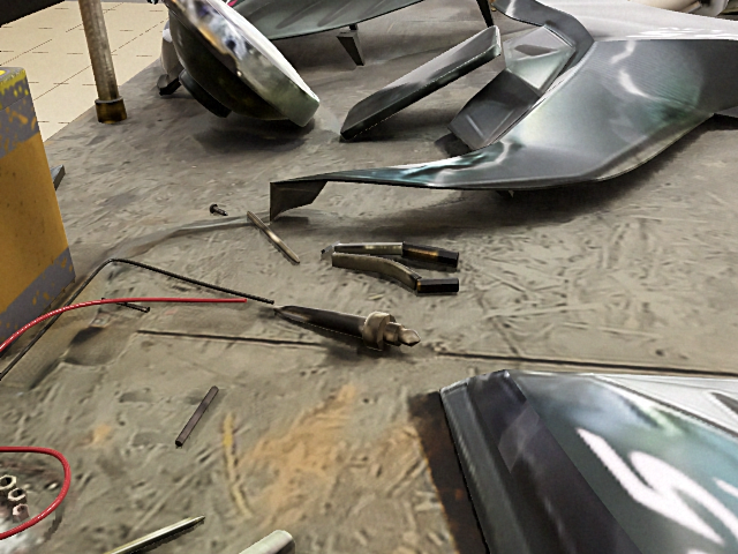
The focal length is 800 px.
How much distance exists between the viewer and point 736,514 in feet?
0.87

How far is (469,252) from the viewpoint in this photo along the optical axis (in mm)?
521

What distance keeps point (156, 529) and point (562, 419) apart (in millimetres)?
172

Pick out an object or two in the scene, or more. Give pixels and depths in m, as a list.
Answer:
- screwdriver [185, 525]: 0.324 m
- thin metal rod [272, 237]: 0.537 m
- dark tapered cylinder [368, 329]: 0.419 m
- round headlight [240, 50]: 0.623 m
- brownish metal post [108, 96]: 0.747 m

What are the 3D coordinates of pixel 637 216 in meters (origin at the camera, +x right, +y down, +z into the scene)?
(0.186, -0.042, 0.558)

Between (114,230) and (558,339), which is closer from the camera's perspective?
(558,339)

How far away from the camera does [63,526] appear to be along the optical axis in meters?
0.33

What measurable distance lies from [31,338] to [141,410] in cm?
10.0

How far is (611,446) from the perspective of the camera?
12.10 inches

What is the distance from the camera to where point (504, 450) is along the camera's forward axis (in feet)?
1.11

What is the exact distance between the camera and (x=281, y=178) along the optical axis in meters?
0.63

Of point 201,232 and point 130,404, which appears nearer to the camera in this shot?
point 130,404

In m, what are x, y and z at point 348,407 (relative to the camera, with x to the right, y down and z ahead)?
(-0.010, 0.064, 0.390)

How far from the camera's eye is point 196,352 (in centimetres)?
43.3

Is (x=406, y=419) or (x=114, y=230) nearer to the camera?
(x=406, y=419)

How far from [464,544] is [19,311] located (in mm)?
279

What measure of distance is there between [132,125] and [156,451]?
0.46 metres

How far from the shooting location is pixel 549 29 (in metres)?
0.73
